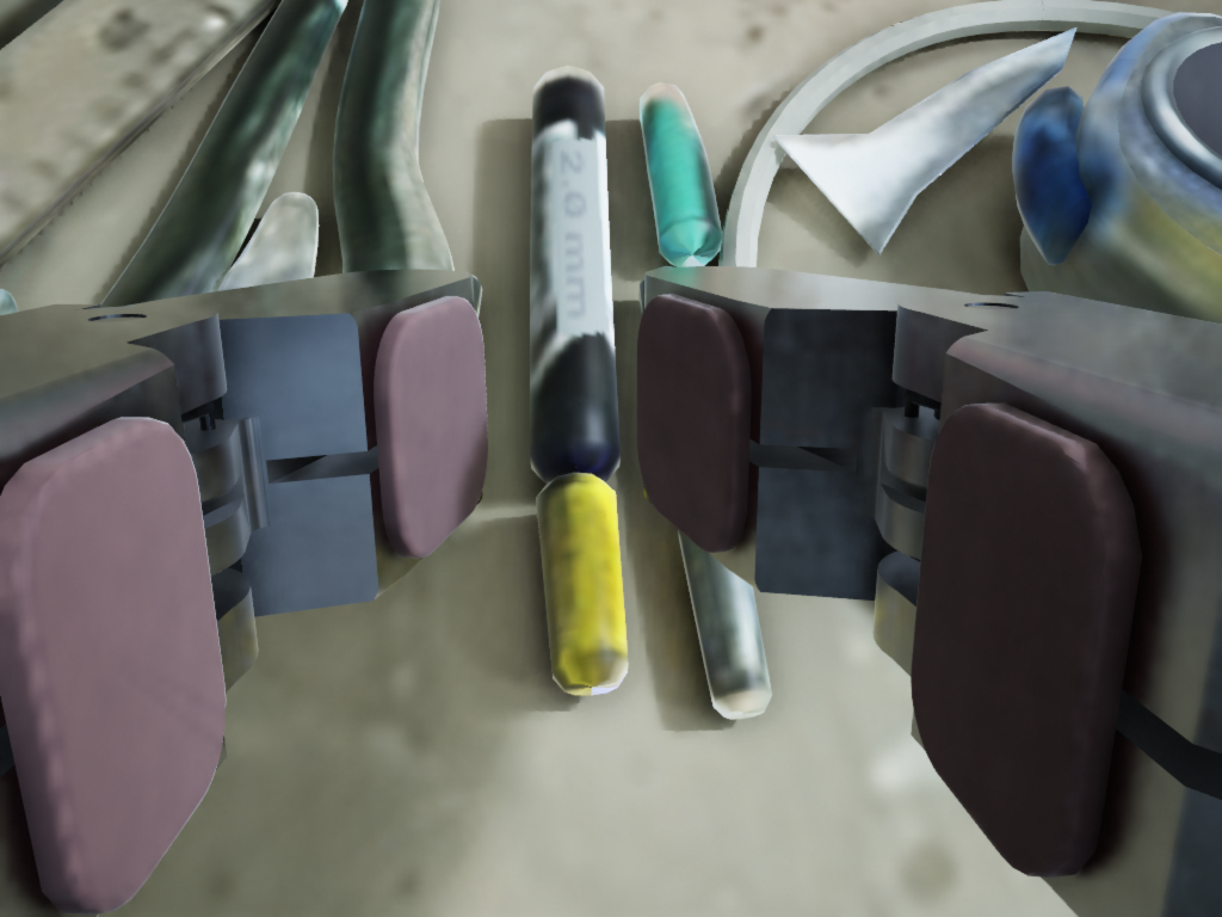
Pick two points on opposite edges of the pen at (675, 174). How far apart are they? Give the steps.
Real size ≈ 1.4 cm
Edge pixels: (649, 179), (709, 170)
Size in the image = √((709 − 649)² + (179 − 170)²) = 61 px
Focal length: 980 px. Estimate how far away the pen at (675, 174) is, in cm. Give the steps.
Depth = focal length × real size / size in the image = 980 × 1.4 / 61 = 22.5 cm
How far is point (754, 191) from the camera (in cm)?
21.9
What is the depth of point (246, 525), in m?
0.101
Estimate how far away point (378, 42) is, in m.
0.237
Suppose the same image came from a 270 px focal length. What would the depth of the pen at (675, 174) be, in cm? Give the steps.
Depth = focal length × real size / size in the image = 270 × 1.4 / 61 = 6.2 cm
